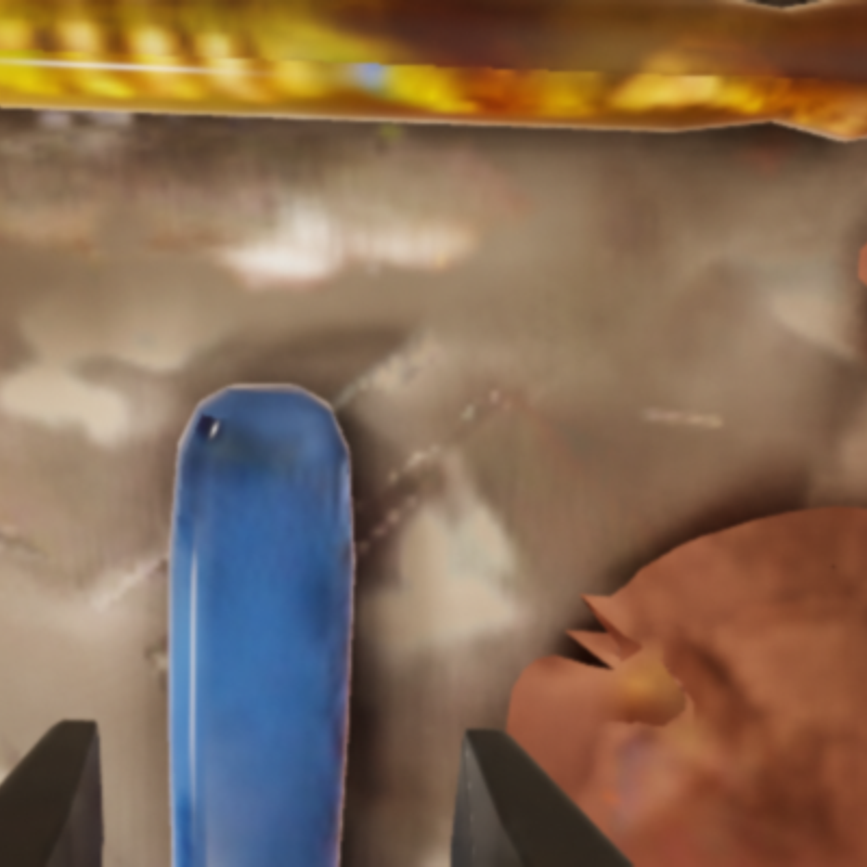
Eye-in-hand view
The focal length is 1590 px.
**Question:** how far forward along the tool axis is the blue handled knife relative to the finger tips
(in m) Round it. Leave out the unit.
**Answer:** 0.02

**Question:** In the picture from the camera on the wrist, what's the up/down difference between point (94,113) and the gripper's direction line? (in m) Round it. Leave out the unit. Positive means up.
**Answer:** 0.04

**Question:** How far is point (594,200) from where the fingertips are? (in m) Round it. Leave out the unit.
**Answer:** 0.06

**Question:** i need the depth for point (94,113)
(in m) Round it. Leave out the unit.
**Answer:** 0.13

**Question:** do i go right to grab point (94,113)? Yes or no?
**Answer:** No

**Question:** Is the separation between point (865,740) and the tool tip below 0.03 m? Yes or no?
**Answer:** No

